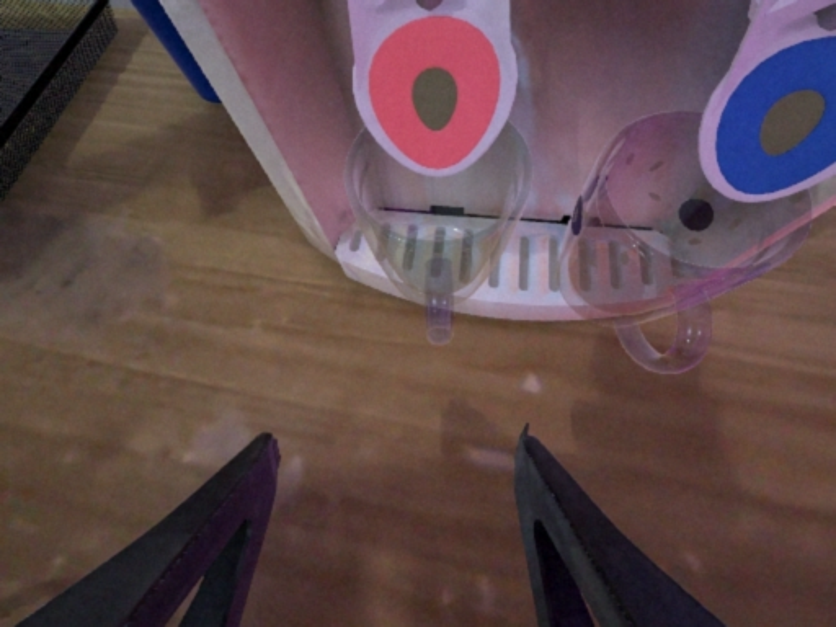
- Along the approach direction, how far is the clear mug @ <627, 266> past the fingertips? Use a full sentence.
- The forward offset of the clear mug @ <627, 266> from the gripper's fingertips along the approach axis is 2.4 inches.
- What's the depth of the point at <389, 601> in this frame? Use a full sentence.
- The range from the camera to the point at <389, 601> is 7.0 inches.
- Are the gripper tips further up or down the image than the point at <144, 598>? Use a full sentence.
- The gripper tips are further up in the image.
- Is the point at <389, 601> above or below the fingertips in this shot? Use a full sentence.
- In the shot, the point at <389, 601> is below the fingertips.
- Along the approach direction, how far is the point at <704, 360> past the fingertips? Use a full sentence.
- Along the gripper's pointing direction, the point at <704, 360> lies ahead of the fingertips by 4.1 inches.
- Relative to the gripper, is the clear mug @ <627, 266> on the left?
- no
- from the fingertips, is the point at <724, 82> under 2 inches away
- no
